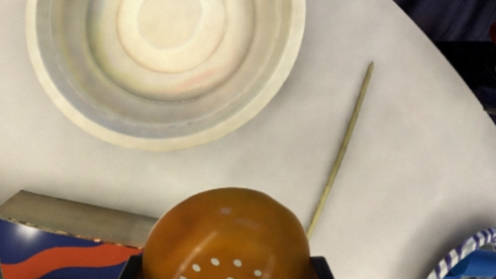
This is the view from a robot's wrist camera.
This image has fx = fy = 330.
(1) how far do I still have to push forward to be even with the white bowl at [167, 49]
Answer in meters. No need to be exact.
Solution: I'd say 0.10 meters.
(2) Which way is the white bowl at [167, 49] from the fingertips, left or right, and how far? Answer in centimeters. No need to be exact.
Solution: Looks like 4 centimeters to the left.
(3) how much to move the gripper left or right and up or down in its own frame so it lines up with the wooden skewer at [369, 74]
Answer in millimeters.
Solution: The gripper should go 102 millimeters to the right and 86 millimeters up.
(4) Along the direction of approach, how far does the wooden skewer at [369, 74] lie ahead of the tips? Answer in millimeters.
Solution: About 103 millimeters along the axis.
